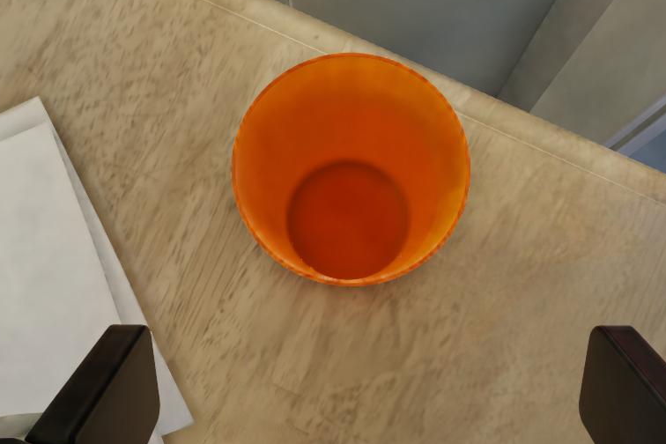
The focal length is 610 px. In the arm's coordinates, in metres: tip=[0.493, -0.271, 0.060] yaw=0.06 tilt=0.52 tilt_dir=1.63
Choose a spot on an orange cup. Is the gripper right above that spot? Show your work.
Orange cup: pixel (314, 173)
Spot straight below the gripper: (352, 339)
Error right in the image ≈ -0.017 m
Error up in the image ≈ 0.075 m
Image right, in the arm's axes = (cos(yaw), sin(yaw)) = (cos(0.06), sin(0.06)) = (0.998, 0.060)
Image up, in the arm's axes = (-sin(yaw), cos(yaw)) = (-0.060, 0.998)
Move = error right · image right + error up · image up = -0.017 · (0.998, 0.060) + 0.075 · (-0.060, 0.998) = (-0.021, 0.074) m
Goal = tip + move = (0.493, -0.271) + (-0.021, 0.074) = (0.472, -0.197) m
Distance to move = √((-0.021)² + 0.074²) = 0.077 m
Lined up (within 0.02 m)? 0.077 ≥ 0.02, so no
